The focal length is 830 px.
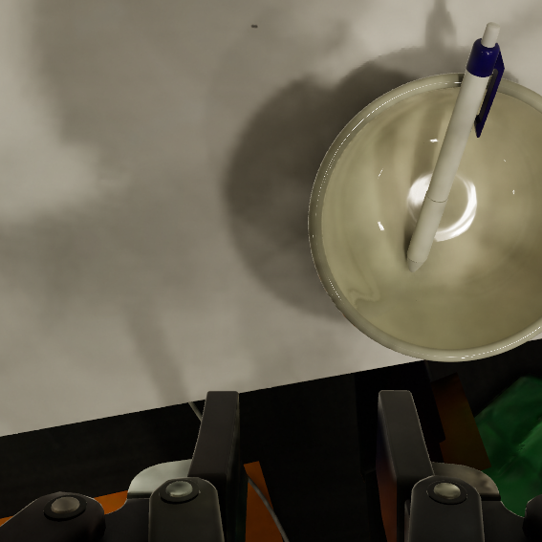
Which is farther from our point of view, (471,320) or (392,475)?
(471,320)

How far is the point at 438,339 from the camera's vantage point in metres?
0.392

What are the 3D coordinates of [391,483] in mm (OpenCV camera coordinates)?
(23, 41, 163)

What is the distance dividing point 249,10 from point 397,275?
0.499ft

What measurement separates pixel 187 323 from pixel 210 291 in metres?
0.022

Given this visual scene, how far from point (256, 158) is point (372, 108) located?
8.9cm

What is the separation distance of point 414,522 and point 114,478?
1.218 metres

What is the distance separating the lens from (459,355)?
38.2cm

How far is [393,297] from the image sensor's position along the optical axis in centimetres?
41.5

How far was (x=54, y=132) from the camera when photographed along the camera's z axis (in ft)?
1.396

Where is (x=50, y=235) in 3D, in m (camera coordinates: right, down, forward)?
(-0.116, -0.019, 0.441)

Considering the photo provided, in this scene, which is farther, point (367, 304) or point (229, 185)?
point (229, 185)

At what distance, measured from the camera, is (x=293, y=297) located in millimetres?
445

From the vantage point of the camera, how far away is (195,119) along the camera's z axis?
421 mm

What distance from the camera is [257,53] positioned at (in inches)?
16.15

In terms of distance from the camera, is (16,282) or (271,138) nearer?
(271,138)

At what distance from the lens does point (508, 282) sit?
0.411 meters

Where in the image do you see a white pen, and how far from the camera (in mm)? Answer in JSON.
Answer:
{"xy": [451, 146], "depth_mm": 360}
